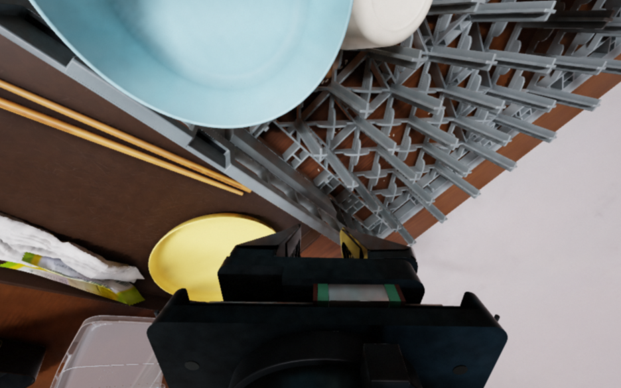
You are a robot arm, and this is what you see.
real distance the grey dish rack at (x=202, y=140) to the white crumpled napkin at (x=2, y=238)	26.0 cm
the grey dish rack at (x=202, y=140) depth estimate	18.3 cm
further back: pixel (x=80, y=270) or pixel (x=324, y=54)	pixel (x=80, y=270)
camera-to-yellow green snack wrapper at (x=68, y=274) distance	28.2 cm
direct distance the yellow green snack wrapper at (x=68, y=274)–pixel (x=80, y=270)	1.0 cm
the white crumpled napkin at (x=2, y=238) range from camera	25.2 cm
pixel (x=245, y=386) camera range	6.1 cm
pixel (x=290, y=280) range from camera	7.9 cm
